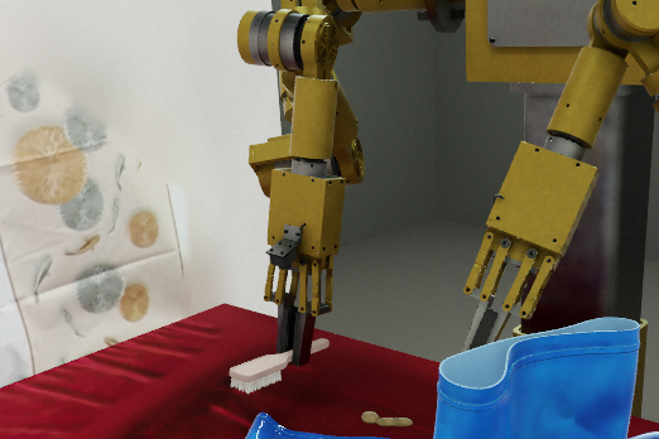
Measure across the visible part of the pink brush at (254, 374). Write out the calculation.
Actual size ≈ 7.3 cm
Edges: (231, 383), (287, 363)
Size in the image = sqrt((287 - 231)^2 + (383 - 363)^2) = 59 px
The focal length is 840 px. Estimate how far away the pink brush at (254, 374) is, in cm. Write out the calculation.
Depth = focal length * actual size / size in the image = 840 * 7.3 / 59 = 103.9 cm
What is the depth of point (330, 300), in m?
1.038
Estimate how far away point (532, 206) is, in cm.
85.5
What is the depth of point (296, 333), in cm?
104.8
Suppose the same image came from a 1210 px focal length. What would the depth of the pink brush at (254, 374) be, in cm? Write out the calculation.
Depth = focal length * actual size / size in the image = 1210 * 7.3 / 59 = 149.7 cm
